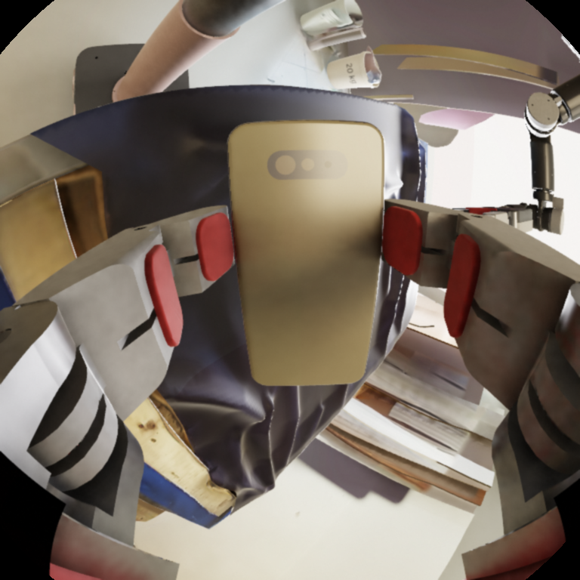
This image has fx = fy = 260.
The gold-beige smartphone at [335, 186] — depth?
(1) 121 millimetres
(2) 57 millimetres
(1) 121 millimetres
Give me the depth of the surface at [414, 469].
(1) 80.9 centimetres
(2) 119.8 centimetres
(2) 119.8 centimetres
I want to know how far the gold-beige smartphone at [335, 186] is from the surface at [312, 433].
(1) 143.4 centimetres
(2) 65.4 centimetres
(2) 65.4 centimetres
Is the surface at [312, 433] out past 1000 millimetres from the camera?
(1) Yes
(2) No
(2) No
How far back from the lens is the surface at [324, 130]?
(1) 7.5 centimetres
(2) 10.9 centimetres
(2) 10.9 centimetres
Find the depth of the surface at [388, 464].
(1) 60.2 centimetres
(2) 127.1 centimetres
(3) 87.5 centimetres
(2) 127.1 centimetres
